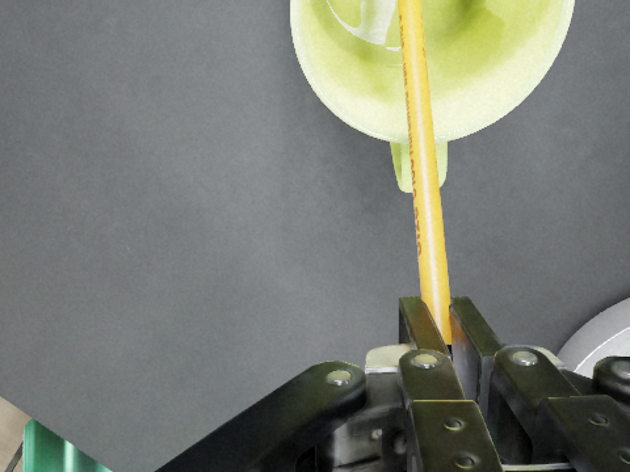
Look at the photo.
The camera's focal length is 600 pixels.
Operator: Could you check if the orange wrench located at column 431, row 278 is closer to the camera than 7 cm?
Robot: no
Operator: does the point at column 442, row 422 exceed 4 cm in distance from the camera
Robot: yes
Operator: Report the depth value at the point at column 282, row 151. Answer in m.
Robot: around 0.311 m
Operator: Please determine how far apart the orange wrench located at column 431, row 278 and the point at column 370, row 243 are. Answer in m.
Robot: around 0.178 m
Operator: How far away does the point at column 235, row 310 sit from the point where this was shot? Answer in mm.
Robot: around 367 mm
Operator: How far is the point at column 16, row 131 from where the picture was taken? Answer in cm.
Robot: around 30.5 cm
